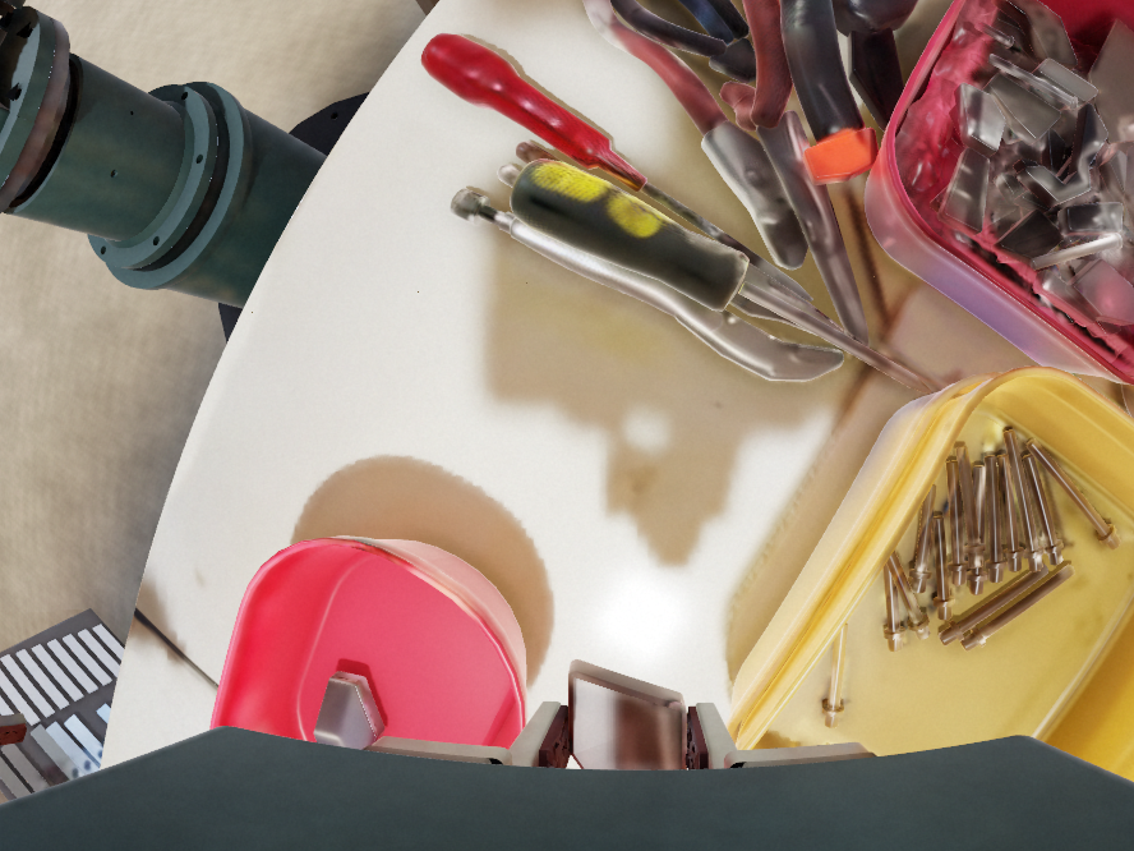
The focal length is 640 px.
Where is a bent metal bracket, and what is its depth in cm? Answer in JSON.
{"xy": [1032, 179], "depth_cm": 20.8}
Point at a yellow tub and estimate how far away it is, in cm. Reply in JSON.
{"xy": [801, 610], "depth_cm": 22.8}
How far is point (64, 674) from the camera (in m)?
0.931
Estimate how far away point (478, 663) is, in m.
0.291
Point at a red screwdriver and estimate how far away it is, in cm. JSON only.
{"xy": [457, 65], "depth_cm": 24.7}
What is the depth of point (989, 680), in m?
0.246
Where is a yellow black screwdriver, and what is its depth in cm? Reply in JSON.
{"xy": [557, 199], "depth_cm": 23.3}
